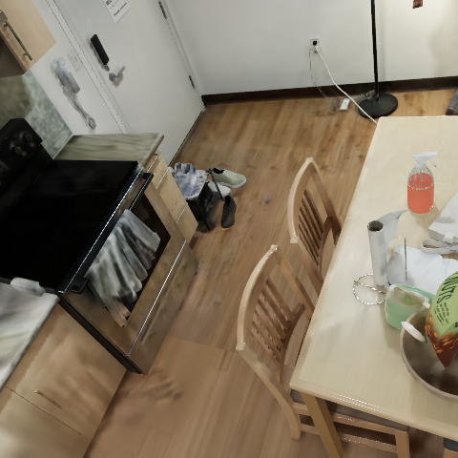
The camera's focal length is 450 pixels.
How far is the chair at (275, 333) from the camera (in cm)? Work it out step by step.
Actual size ≈ 55.9 cm
Opposite edges: (272, 245), (278, 401)
Size in pixels = √((278 - 272)² + (401 - 245)²) = 156 px
Depth = focal length × actual size / size in pixels = 450 × 55.9 / 156 = 161.2 cm
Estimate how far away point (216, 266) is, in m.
2.781
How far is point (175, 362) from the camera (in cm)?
243.7
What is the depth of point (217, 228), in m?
2.997
